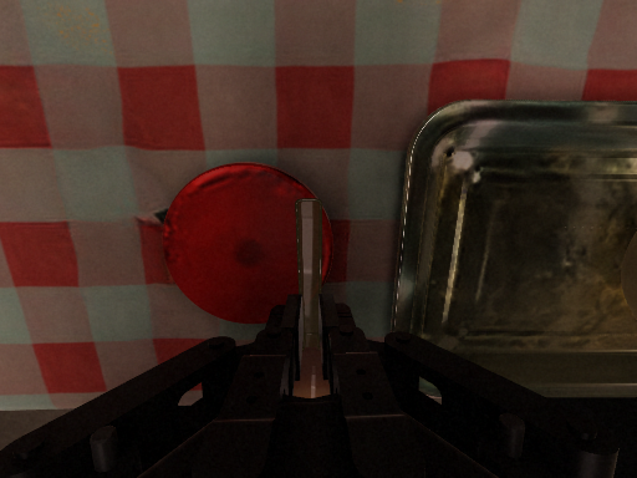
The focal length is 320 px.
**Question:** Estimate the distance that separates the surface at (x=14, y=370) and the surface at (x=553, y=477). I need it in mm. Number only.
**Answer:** 299

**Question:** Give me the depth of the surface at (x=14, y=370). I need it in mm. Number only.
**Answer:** 219

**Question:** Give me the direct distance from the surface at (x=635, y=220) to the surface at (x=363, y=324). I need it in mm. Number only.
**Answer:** 176

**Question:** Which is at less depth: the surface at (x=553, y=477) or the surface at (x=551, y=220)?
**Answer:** surface at (x=553, y=477)

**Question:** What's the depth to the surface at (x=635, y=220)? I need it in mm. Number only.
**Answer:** 195

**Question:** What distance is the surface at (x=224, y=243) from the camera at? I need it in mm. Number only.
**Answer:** 181

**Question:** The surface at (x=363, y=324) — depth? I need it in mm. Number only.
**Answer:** 215

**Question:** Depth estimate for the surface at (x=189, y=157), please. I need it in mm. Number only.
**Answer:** 179

